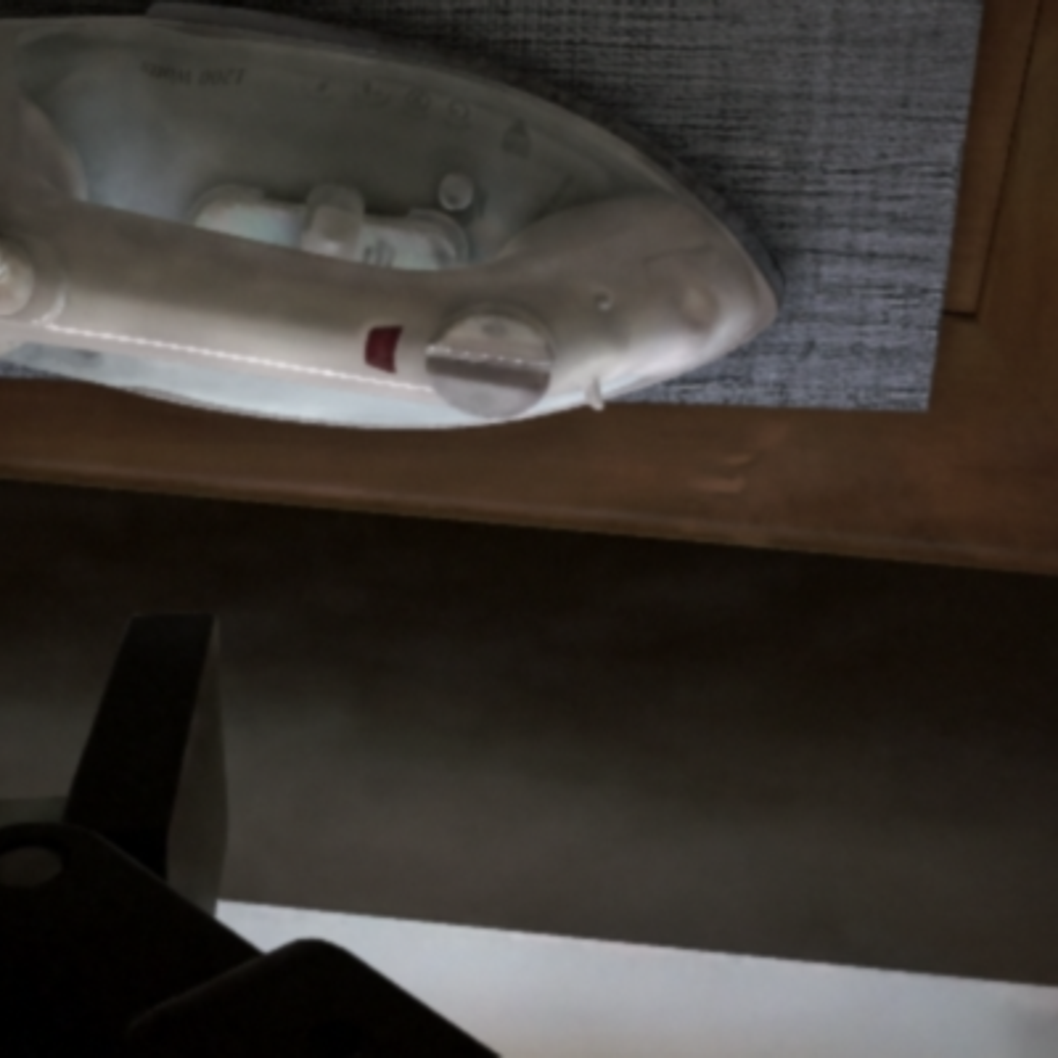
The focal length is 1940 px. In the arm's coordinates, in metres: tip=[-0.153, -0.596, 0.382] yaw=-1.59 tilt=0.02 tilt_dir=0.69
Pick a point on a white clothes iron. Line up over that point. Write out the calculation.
White clothes iron: at (125, 144)
Going straight down, the gripper lands at: (523, 49)
Gap right in the picture ~ -0.110 m
Gap up in the picture ~ -0.016 m
Picture right, in the arm's axes = (cos(yaw), sin(yaw)) = (cos(-1.59), sin(-1.59)) = (-0.019, -1.000)
Picture up, in the arm's axes = (-sin(yaw), cos(yaw)) = (1.000, -0.019)
Move = gap right * picture right + gap up * picture up = -0.110 * (-0.019, -1.000) + (-0.016) * (1.000, -0.019) = (-0.014, 0.110) m
Target = tip + move = (-0.153, -0.596) + (-0.014, 0.110) = (-0.167, -0.486) m
Length of the move = sqrt((-0.014)**2 + 0.110**2) = 0.111 m
Lined up to begin with (within 0.02 m)? 0.111 >= 0.02, so no
